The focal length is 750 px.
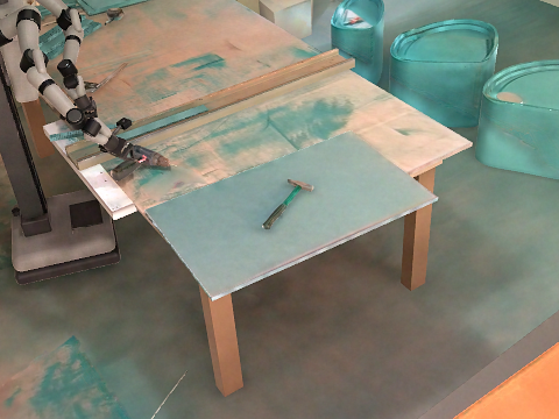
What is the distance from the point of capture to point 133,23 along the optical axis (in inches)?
155.47

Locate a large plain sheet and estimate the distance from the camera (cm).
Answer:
(358, 182), 273.7 cm

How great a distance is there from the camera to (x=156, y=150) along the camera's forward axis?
3.00 metres

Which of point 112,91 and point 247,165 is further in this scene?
point 112,91

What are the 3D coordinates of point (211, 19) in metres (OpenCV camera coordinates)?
(-0.356, -0.996, 3.941)

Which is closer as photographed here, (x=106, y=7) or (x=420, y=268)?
(x=420, y=268)

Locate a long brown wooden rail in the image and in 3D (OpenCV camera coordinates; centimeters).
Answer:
[247, 89], at (-14.1, -53.1, 331.6)

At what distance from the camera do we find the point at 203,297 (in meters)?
2.74

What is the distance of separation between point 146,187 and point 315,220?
67.0cm

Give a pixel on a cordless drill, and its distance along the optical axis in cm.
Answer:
(125,167), 284.3 cm

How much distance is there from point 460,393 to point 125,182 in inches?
56.05

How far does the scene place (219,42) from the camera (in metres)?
3.72

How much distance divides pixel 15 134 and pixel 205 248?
128.4 centimetres

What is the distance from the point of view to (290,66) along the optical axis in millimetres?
3401

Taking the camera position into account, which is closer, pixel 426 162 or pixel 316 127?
pixel 426 162

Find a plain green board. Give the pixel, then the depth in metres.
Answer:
(129, 135), 3.039 metres

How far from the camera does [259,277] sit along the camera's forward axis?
7.811 feet

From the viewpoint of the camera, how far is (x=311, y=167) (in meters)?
2.83

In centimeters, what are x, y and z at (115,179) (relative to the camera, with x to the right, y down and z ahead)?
(-61.7, -11.2, 284.4)

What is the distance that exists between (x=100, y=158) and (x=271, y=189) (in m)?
0.71

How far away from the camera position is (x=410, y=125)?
3043mm
